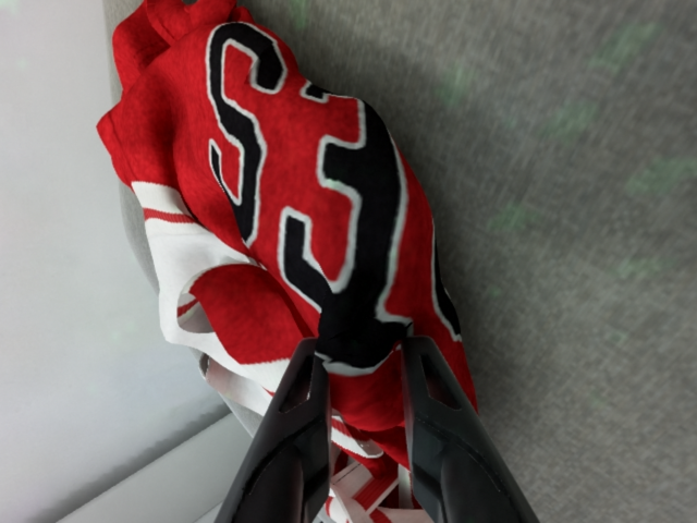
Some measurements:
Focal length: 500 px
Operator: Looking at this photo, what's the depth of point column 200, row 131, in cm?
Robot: About 14.2 cm
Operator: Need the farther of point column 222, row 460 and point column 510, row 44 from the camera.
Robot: Point column 222, row 460
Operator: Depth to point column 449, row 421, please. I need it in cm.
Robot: About 7.7 cm
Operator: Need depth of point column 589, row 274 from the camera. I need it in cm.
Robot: About 11.9 cm
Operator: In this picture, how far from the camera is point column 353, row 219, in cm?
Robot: About 10.5 cm
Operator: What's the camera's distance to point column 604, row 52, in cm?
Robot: About 10.0 cm
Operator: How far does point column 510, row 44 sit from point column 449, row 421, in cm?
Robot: About 8.3 cm
